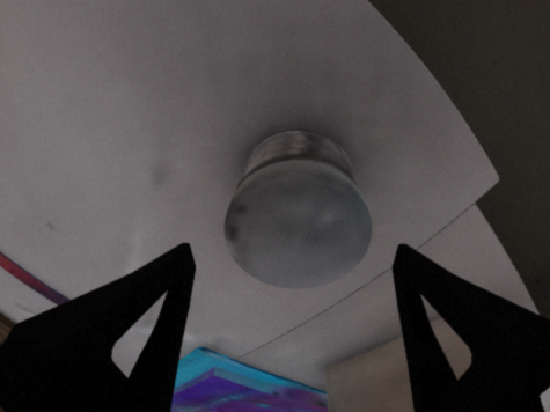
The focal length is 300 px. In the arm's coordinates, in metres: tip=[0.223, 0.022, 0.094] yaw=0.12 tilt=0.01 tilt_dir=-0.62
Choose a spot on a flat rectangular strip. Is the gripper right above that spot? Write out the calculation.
Flat rectangular strip: pixel (11, 269)
Spot straight below the gripper: (293, 245)
Gap right in the picture ≈ -0.313 m
Gap up in the picture ≈ -0.104 m
Picture right, in the arm's axes = (cos(yaw), sin(yaw)) = (cos(0.12), sin(0.12)) = (0.993, 0.120)
Picture up, in the arm's axes = (-sin(yaw), cos(yaw)) = (-0.120, 0.993)
Move = gap right · picture right + gap up · picture up = -0.313 · (0.993, 0.120) + (-0.104) · (-0.120, 0.993) = (-0.298, -0.141) m
Goal = tip + move = (0.223, 0.022) + (-0.298, -0.141) = (-0.075, -0.119) m
Length of the move = √((-0.298)² + (-0.141)²) = 0.330 m
Lined up (within 0.02 m)? 0.330 ≥ 0.02, so no
